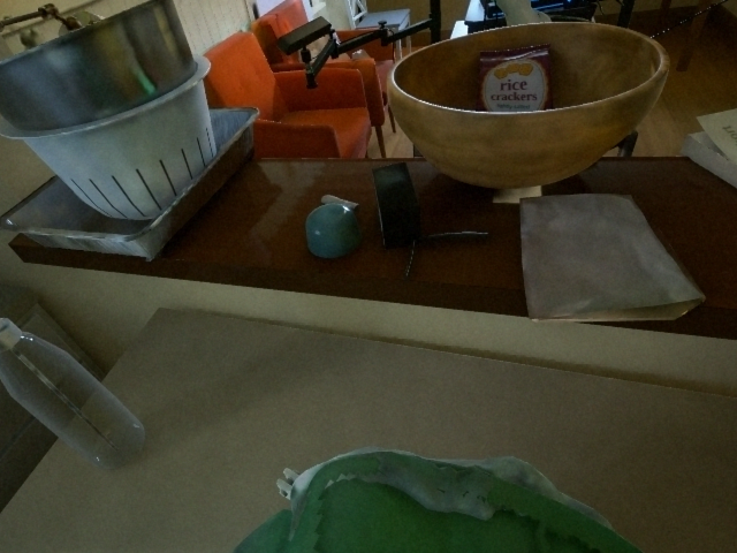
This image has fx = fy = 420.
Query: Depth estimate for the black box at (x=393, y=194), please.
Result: 45.1 cm
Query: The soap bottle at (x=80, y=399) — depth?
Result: 40.8 cm
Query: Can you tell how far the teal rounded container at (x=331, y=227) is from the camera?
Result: 45.1 cm
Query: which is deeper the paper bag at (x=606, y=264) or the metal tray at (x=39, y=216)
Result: the metal tray
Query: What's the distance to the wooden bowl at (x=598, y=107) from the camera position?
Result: 37.0 cm
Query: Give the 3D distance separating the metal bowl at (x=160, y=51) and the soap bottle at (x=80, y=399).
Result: 37.6 cm
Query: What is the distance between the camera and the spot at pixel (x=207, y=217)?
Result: 56.5 cm
